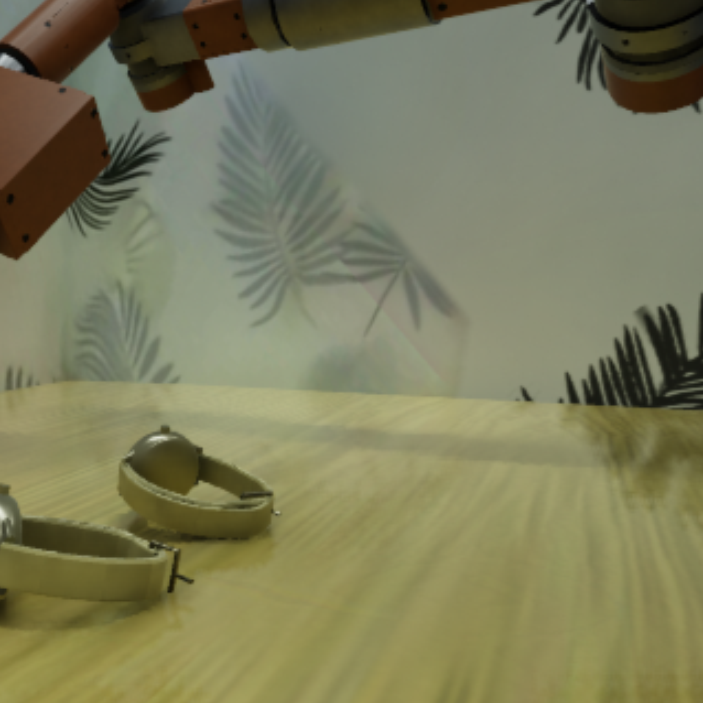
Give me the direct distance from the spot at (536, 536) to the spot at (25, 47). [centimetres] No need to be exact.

Somewhere around 38 centimetres.

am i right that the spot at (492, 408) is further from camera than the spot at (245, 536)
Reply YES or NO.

YES

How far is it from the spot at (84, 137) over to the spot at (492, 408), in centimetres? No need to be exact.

It's about 38 centimetres.

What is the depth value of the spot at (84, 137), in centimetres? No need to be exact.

Depth: 43 centimetres.

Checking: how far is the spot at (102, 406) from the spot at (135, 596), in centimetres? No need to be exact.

About 43 centimetres.

